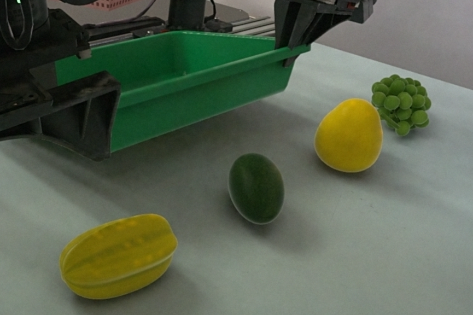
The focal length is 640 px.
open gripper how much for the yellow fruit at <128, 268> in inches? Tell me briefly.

About 2.4 in, judging by the image.

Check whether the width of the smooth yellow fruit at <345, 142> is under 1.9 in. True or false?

false

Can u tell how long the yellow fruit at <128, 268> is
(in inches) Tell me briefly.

4.0 in end to end.

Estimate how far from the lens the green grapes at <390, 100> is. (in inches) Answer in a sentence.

I'd say 32.6 in.

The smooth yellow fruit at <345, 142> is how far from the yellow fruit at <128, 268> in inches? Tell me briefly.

~13.4 in

